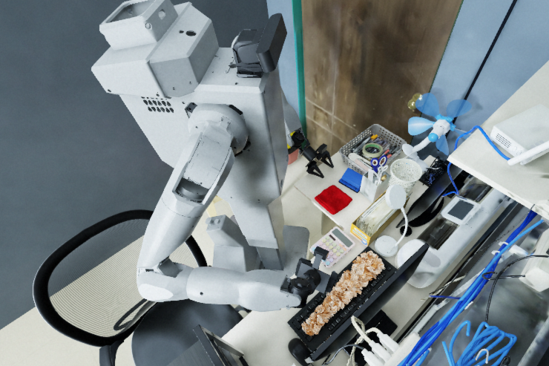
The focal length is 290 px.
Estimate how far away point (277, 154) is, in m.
0.89
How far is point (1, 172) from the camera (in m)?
1.35
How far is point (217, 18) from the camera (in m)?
1.58
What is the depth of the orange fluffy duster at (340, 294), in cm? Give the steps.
True size ≈ 39.5 cm
Edges: (305, 333), (377, 255)
Size in the image = √((377 - 305)² + (333 - 255)²) = 106 px
Distance = focal length × true size / size in the image = 290 × 39.5 / 106 = 108.1 cm
